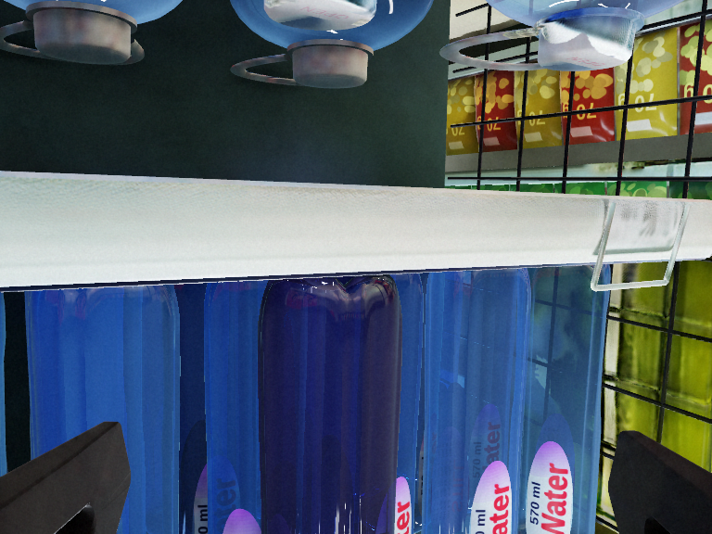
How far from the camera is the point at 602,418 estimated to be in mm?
465

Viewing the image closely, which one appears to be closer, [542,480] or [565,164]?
[542,480]

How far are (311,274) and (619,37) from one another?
206 mm

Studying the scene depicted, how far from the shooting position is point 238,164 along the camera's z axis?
487mm

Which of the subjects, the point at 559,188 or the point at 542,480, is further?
the point at 559,188

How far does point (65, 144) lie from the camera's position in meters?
0.42

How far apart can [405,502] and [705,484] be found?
282 millimetres

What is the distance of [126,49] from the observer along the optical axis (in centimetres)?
34.1

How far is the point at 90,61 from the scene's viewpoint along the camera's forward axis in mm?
359

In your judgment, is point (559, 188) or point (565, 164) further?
point (559, 188)

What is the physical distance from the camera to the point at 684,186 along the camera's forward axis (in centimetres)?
39.3

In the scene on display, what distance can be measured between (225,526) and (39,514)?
0.797 ft

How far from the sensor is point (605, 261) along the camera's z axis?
0.32m

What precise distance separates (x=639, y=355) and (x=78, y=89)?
0.43 meters

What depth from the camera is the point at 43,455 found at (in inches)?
3.70

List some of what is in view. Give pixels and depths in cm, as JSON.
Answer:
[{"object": "water jug", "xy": [578, 31], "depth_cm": 31.3}]

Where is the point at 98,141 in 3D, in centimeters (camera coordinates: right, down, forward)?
(-18.1, -8.8, 43.5)

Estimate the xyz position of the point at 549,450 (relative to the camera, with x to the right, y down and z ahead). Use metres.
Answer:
(0.125, 0.118, 0.400)
